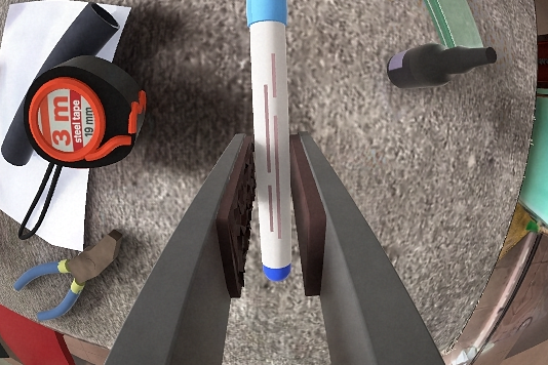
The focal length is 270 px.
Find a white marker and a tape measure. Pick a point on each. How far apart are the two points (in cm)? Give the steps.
White marker: pixel (261, 24), depth ~ 7.2 cm
Tape measure: pixel (65, 102), depth ~ 11.2 cm
Gap across the image ~ 11.1 cm
Depth gap = 11.2 - 7.2 = 4.0 cm
Total distance = sqrt(gap across the image**2 + depth gap**2) = sqrt(11.1**2 + 4.0**2) = 11.8 cm
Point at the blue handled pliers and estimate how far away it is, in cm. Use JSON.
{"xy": [93, 253], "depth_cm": 18.9}
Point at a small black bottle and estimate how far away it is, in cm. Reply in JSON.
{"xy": [454, 61], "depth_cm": 9.6}
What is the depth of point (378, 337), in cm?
2.2
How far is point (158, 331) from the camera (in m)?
0.023
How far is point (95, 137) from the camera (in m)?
0.129
